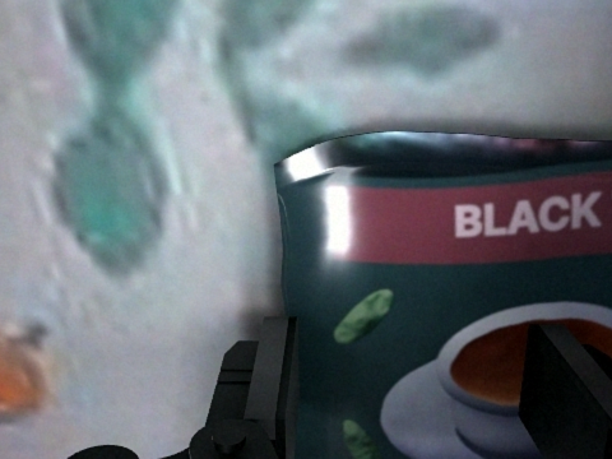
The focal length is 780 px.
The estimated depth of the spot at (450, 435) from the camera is 16.4 cm.
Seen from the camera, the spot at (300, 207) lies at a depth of 14.9 cm.
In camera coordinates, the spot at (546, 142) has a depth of 14.2 cm.
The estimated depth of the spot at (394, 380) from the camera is 15.9 cm.
